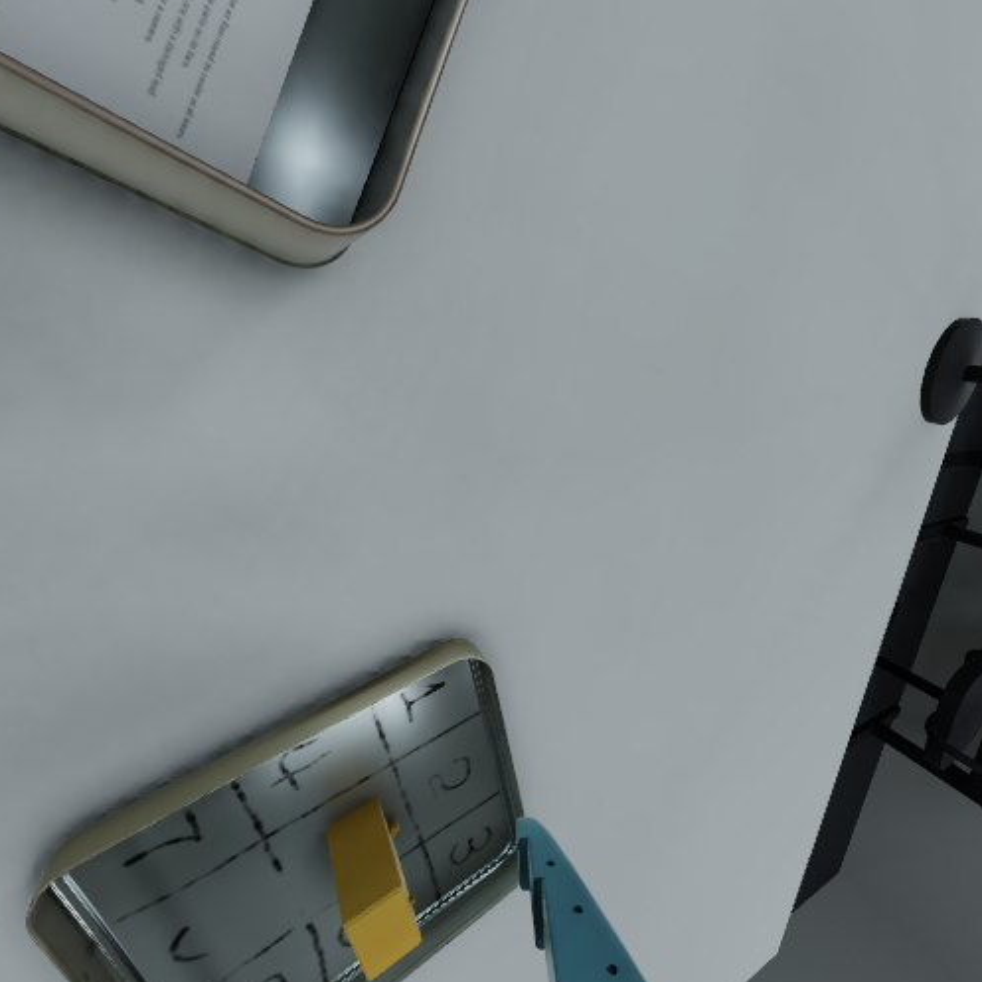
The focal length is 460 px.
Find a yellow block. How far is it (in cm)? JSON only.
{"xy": [388, 933], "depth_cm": 18.3}
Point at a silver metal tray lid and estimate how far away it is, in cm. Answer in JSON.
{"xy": [174, 919], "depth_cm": 18.3}
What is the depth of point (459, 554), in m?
0.205
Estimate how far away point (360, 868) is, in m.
0.188
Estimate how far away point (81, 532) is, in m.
0.139
